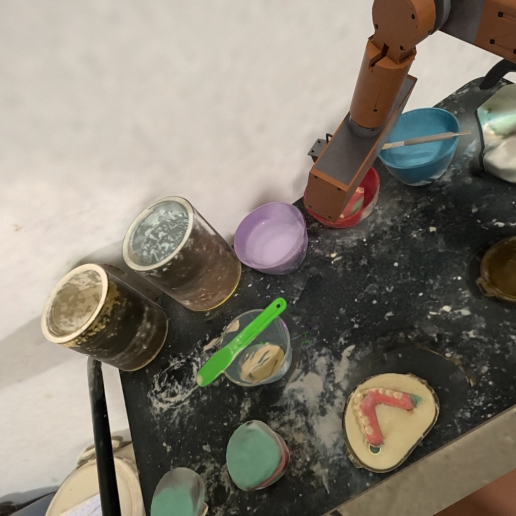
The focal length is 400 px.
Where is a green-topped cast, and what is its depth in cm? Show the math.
Position in the image: (250, 453)
Edges: (241, 425), (270, 484)
Span in the image = √((270 − 241)² + (484 − 425)²) = 66 px
True span ≈ 7.4 cm
Distance from the camera = focal length × true span ÷ span in the image = 400 × 7.4 ÷ 66 = 44.8 cm
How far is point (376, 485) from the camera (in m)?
0.414
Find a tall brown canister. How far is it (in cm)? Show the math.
Position in the image: (209, 262)
Edges: (135, 218), (236, 287)
Span in the image = √((236 − 135)² + (287 − 218)²) = 122 px
True span ≈ 18.3 cm
Distance from the camera = focal length × true span ÷ span in the image = 400 × 18.3 ÷ 122 = 60.0 cm
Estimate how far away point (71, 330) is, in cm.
60.7
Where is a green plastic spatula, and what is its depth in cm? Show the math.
Position in the image: (232, 349)
Edges: (197, 383), (283, 298)
Span in the image = √((283 − 197)² + (383 − 298)²) = 121 px
True span ≈ 15.1 cm
Distance from the camera = focal length × true span ÷ span in the image = 400 × 15.1 ÷ 121 = 49.9 cm
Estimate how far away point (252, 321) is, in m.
0.506
